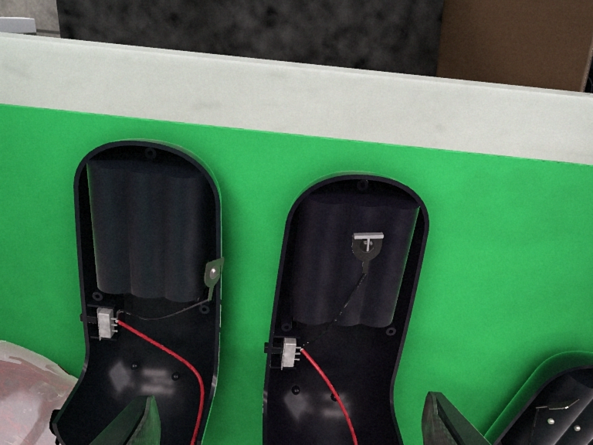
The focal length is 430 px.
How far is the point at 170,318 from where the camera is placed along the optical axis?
20.7cm

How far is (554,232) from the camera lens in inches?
7.27

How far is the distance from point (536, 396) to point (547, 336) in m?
0.03

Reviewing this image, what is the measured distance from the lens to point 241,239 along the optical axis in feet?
0.63

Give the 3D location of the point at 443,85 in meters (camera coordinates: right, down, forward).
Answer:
(0.055, -0.052, 0.164)

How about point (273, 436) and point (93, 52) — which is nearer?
point (93, 52)

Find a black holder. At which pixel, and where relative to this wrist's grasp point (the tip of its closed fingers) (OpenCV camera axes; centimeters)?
[365, 297], offset (2.8, -2.3, 5.4)

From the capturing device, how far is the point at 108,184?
15.3 cm

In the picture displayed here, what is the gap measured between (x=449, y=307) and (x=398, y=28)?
29.54 inches

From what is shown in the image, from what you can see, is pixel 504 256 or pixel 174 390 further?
pixel 174 390

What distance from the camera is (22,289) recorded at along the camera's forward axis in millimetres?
206

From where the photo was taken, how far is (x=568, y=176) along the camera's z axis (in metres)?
0.17

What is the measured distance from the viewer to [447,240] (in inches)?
7.40

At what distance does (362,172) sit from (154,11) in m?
0.82

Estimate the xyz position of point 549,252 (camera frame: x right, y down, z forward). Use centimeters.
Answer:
(11.0, 1.3, 18.9)

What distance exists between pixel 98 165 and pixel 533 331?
203 mm

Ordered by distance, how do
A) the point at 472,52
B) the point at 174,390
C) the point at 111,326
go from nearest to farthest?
the point at 111,326
the point at 174,390
the point at 472,52

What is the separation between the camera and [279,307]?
0.608 ft
